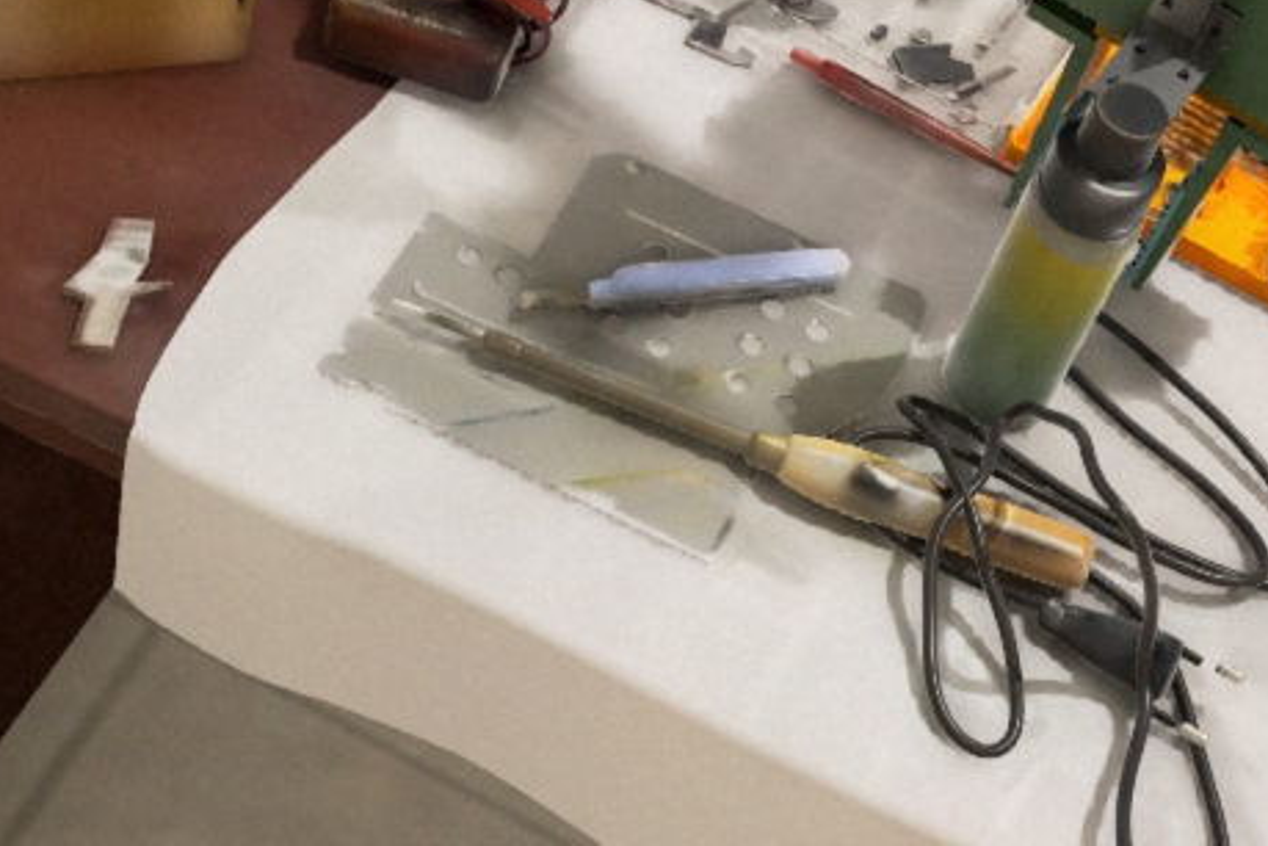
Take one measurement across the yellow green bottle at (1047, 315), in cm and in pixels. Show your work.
Actual size ≈ 3.6 cm
Endpoints: (983, 280), (1085, 335)
Size in pixels = sqrt((1085 - 983)^2 + (335 - 280)^2) = 116 px
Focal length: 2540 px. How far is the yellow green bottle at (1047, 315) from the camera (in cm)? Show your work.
Distance = focal length * actual size / size in pixels = 2540 * 3.6 / 116 = 78.8 cm
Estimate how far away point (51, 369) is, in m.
0.824
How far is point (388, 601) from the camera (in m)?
0.806
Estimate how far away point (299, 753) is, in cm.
156.9
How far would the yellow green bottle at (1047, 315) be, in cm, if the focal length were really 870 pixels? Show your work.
Distance = focal length * actual size / size in pixels = 870 * 3.6 / 116 = 27.0 cm
